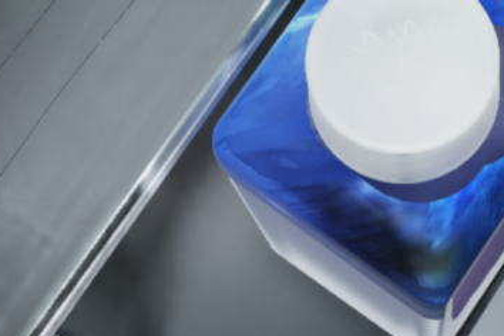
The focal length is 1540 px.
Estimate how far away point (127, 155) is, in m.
0.34
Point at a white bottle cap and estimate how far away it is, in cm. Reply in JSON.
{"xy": [365, 91], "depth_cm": 30.5}
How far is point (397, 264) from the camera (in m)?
0.34
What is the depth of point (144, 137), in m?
0.34
